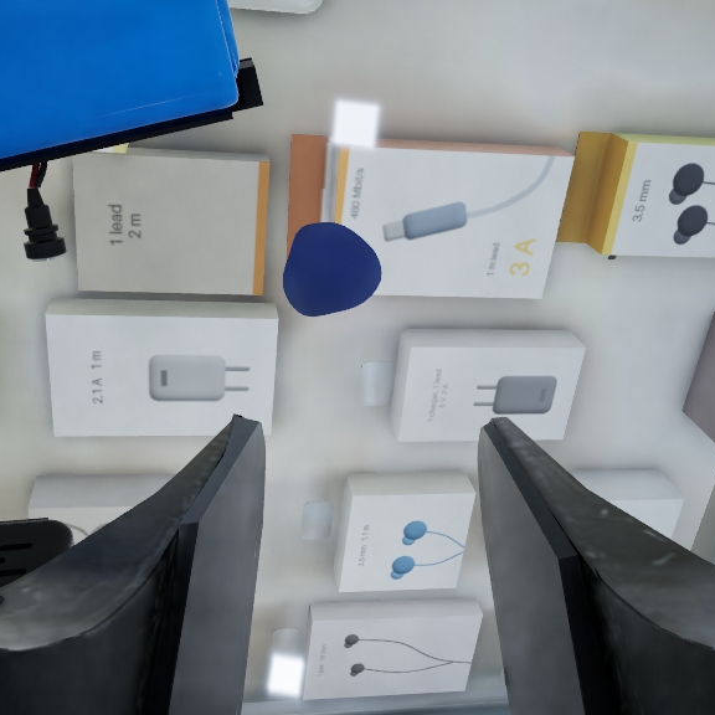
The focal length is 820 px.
How far do I shift left or right to line up with the blue pry pick seen at <323, 278>?
=> Should be 1.0 cm left.
remaining gripper advance to the point at <9, 78>?
=> It's 7.0 cm.
Side offset from my fingertips to the point at <226, 27>?
=> Probably 3.0 cm left.
How far ahead along the tool axis is the blue pry pick seen at <323, 278> from the TCP?
=> Approximately 7.5 cm.
The gripper needs to line up with the point at <108, 10>; what side-to-side move does that take?
=> 5.3 cm left.
How far left or right of the fingertips is the point at <9, 78>?
=> Maybe 7.5 cm left.
